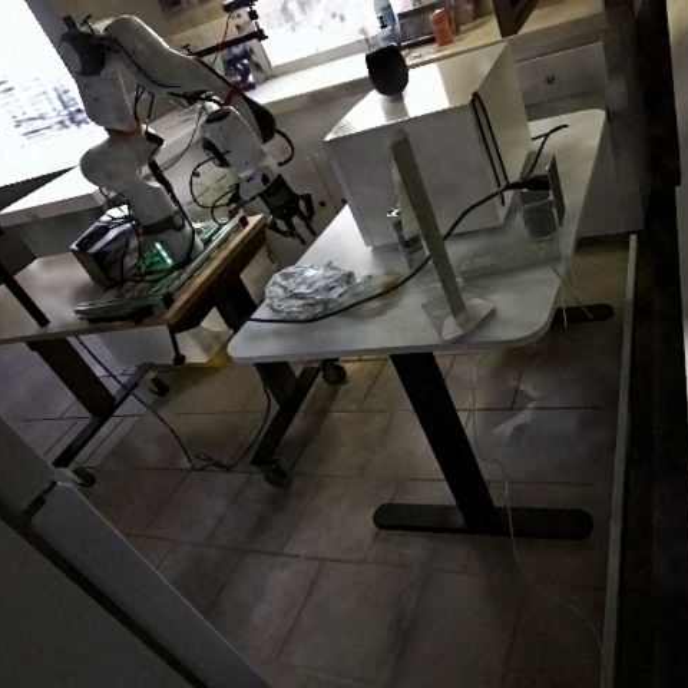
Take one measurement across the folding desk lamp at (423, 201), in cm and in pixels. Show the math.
Actual size ≈ 39.2 cm
Edge pixels: (397, 130), (471, 332)
Size in the image = √((471 − 397)² + (332 − 130)²) = 215 px
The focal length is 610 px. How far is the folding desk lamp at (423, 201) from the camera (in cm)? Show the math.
Distance from the camera = focal length × actual size / size in the image = 610 × 39.2 / 215 = 111.2 cm
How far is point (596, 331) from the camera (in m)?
2.272
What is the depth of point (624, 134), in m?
2.352
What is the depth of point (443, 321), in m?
1.236
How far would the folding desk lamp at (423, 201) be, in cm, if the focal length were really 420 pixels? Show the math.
Distance from the camera = focal length × actual size / size in the image = 420 × 39.2 / 215 = 76.6 cm
